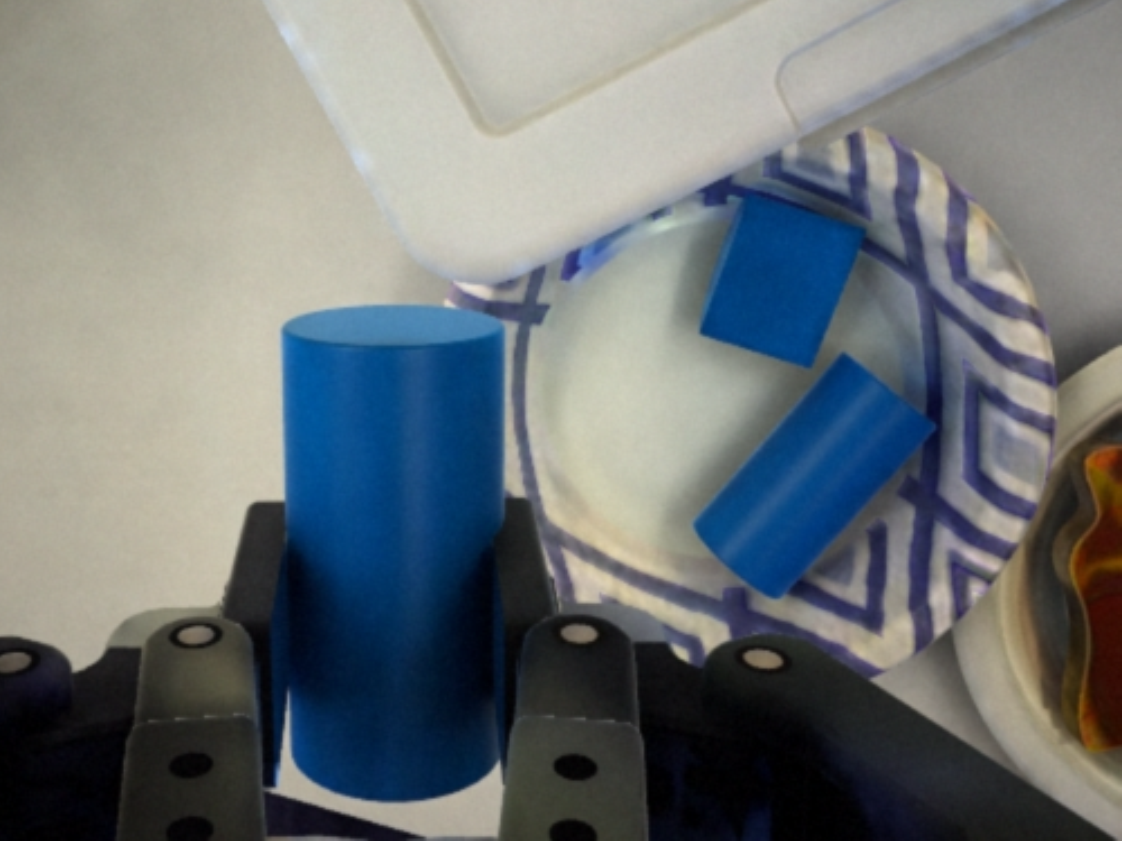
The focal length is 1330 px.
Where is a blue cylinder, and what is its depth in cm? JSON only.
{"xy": [739, 525], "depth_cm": 33.7}
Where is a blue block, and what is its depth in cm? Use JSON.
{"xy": [407, 474], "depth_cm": 16.3}
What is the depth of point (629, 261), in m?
0.356
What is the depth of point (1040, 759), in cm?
34.9
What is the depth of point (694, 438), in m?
0.363
